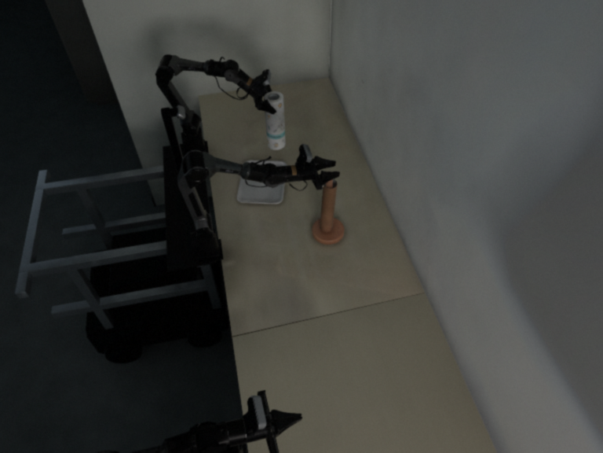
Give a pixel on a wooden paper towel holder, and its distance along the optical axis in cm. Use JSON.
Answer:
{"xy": [319, 237], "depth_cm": 190.7}

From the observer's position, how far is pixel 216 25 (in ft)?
7.54

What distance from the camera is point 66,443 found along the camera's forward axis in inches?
85.38

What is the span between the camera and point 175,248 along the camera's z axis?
1.87 metres

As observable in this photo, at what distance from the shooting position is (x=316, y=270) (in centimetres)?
183.3

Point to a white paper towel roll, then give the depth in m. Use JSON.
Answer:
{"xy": [277, 122], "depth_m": 2.049}

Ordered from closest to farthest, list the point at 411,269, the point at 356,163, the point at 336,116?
the point at 411,269 → the point at 356,163 → the point at 336,116

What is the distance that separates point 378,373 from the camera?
157.0 cm

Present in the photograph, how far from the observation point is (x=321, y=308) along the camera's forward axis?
1.73 meters

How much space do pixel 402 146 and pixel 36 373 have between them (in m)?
2.03

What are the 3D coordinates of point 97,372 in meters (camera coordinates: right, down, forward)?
(-0.990, 0.708, 2.379)

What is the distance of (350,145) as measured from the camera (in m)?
2.29

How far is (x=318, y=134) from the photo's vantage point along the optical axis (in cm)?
233.9

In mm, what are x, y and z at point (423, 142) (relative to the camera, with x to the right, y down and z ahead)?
(386, -265, 1550)

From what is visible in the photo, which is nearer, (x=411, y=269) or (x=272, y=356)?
(x=272, y=356)

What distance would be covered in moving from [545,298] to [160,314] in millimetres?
1714

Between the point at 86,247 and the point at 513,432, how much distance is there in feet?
8.04

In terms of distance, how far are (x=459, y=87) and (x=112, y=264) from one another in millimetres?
1710

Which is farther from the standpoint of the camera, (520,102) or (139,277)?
(139,277)
